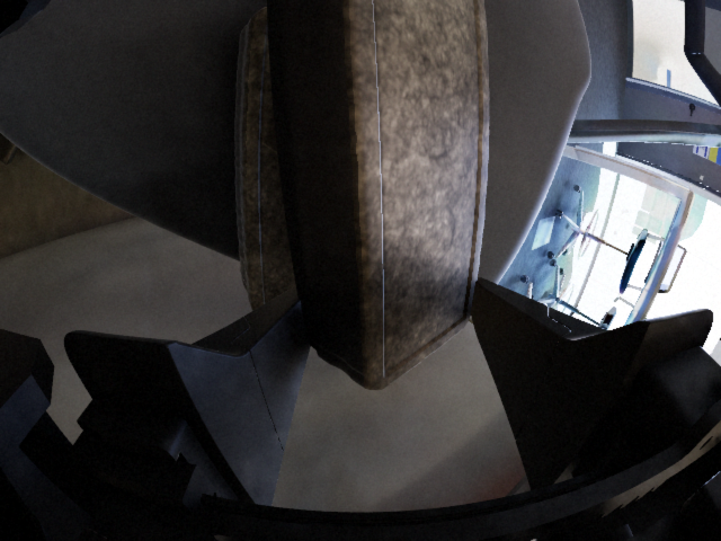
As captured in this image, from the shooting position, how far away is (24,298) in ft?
1.076

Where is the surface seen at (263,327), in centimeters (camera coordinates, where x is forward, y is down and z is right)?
(6.9, 1.3, -2.3)

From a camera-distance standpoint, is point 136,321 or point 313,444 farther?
point 136,321

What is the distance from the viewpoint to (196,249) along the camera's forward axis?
0.514 metres

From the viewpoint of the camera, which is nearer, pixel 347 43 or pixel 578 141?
pixel 347 43

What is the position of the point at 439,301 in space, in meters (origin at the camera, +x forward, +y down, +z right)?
(0.090, 0.009, 0.023)

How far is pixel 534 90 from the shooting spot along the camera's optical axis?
20.8cm

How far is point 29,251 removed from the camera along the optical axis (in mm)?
487

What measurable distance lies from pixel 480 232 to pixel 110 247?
2.325 ft

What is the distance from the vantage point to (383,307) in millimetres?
73

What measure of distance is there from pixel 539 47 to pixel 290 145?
274mm

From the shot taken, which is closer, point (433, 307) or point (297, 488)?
point (433, 307)

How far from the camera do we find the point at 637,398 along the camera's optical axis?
0.036 meters

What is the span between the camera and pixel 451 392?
270 mm

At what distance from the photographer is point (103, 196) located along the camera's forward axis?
4.48 inches

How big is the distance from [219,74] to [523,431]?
0.164 metres

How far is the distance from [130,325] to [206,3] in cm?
37.4
